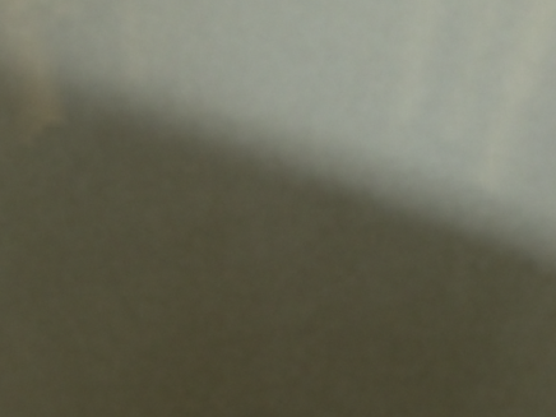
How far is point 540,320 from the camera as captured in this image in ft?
0.332

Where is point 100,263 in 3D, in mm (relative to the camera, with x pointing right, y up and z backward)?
(-18, -6, -110)

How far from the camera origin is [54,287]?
0.352 feet

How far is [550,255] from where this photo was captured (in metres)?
0.097

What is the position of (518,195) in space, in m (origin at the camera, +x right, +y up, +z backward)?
(0.021, 0.001, -0.097)

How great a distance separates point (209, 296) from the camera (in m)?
0.120

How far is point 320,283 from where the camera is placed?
118 millimetres

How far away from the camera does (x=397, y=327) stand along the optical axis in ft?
0.388

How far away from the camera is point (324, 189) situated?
10.8 centimetres

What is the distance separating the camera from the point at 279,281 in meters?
0.119

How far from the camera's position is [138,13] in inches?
3.64

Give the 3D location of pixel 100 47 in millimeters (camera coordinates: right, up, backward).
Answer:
(-15, 14, -93)
